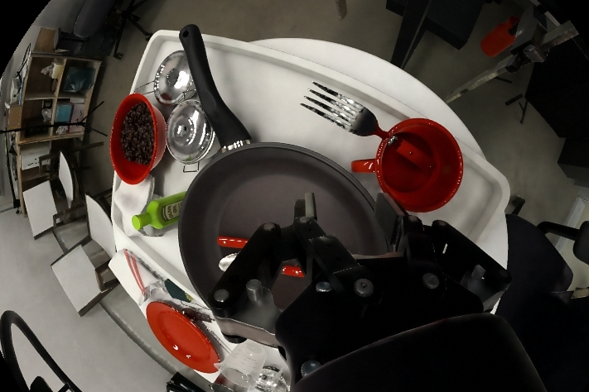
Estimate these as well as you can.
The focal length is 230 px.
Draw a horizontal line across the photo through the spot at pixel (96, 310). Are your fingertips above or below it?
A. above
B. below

A. above

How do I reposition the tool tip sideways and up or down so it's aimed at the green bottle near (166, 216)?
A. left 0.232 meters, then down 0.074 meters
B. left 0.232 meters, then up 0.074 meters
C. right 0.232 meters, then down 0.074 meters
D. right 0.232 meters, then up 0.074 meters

A. left 0.232 meters, then down 0.074 meters

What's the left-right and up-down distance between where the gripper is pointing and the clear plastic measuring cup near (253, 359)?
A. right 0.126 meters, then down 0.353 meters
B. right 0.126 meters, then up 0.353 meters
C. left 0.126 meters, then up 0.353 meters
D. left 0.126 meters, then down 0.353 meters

D. left 0.126 meters, then down 0.353 meters

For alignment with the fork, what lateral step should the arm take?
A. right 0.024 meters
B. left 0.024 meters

A. right 0.024 meters

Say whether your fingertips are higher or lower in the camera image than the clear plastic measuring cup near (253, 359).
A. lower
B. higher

B. higher

